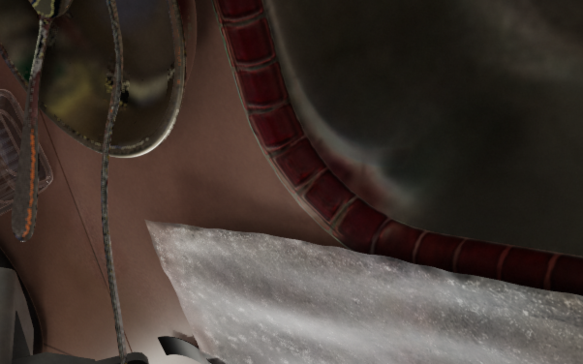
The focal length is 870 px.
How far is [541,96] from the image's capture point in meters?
0.44

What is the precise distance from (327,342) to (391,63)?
0.14 m

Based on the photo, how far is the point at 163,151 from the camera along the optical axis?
0.46 metres

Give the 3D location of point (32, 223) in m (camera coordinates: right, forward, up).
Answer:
(-0.142, 0.476, -0.023)

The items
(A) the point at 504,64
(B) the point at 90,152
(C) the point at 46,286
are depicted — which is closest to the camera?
(A) the point at 504,64

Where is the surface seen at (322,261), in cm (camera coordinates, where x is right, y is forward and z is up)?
(1.4, 40.0, -3.7)

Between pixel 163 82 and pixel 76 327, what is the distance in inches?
11.14

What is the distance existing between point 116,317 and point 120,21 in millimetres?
207

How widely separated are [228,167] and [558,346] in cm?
18.0

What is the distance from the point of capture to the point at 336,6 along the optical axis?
0.41 meters

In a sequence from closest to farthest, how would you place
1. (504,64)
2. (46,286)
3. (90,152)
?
(504,64) → (90,152) → (46,286)

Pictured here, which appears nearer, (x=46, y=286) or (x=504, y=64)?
(x=504, y=64)

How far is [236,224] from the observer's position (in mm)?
445

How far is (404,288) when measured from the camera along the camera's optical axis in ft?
1.22

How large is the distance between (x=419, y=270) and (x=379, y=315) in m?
0.04

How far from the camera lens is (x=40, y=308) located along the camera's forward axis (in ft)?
2.21

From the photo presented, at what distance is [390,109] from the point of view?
0.42 m

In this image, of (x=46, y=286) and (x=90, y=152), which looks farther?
(x=46, y=286)

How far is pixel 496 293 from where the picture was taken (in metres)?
0.34

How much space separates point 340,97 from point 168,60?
84 millimetres

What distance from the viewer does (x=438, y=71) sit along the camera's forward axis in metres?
0.44

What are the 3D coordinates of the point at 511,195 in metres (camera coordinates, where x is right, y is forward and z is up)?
(0.096, 0.379, -0.006)
